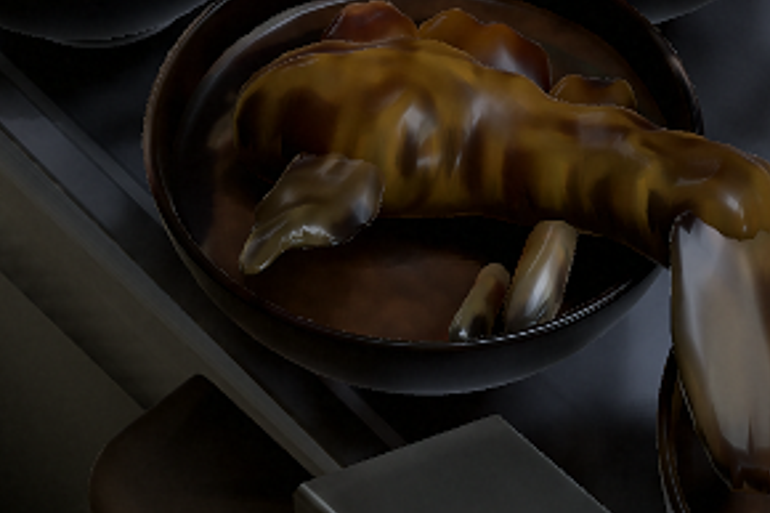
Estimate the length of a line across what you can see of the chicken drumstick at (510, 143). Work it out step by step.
Actual size ≈ 2.9 cm
Edges: (496, 219), (523, 74)
Size in pixels = √((523 − 496)² + (219 − 74)²) = 147 px
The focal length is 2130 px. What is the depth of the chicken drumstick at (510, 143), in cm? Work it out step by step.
Depth = focal length × actual size ÷ size in pixels = 2130 × 2.9 ÷ 147 = 42.0 cm
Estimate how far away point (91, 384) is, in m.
0.545
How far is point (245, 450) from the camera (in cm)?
44.5
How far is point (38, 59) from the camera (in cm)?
50.1
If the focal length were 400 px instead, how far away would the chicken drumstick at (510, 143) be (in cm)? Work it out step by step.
Depth = focal length × actual size ÷ size in pixels = 400 × 2.9 ÷ 147 = 7.9 cm
